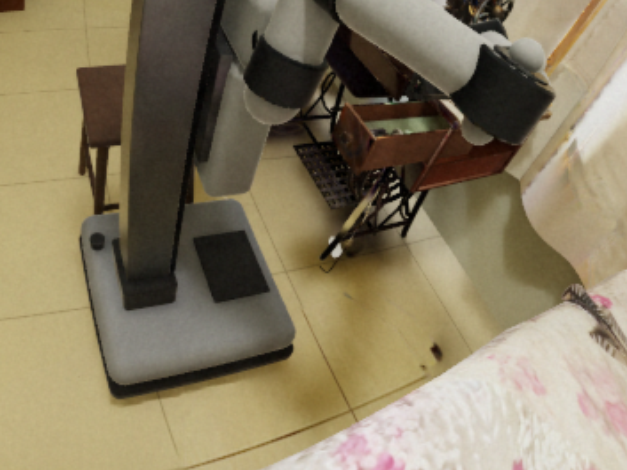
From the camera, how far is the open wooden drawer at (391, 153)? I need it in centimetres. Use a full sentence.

The camera is separated from the open wooden drawer at (391, 153) by 97.5 cm.

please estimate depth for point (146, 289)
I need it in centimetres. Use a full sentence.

The camera sees point (146, 289) at a depth of 104.2 cm.

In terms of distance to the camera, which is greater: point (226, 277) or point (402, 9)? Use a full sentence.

Looking at point (226, 277) and point (402, 9), the one further back is point (226, 277).

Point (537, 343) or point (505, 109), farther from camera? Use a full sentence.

Of the two, point (537, 343) and point (505, 109), the farther is point (537, 343).

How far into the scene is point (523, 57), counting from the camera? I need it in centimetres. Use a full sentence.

Point (523, 57) is at a depth of 38.5 cm.

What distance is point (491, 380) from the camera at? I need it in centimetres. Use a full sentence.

From the lens, point (491, 380) is about 66.0 cm away.

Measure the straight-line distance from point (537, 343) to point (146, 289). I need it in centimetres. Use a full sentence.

Between point (537, 343) and point (146, 289), the distance is 79.7 cm.

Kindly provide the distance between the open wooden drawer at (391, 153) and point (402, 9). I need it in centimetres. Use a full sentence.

The distance separating the open wooden drawer at (391, 153) and point (402, 9) is roughly 55.9 cm.

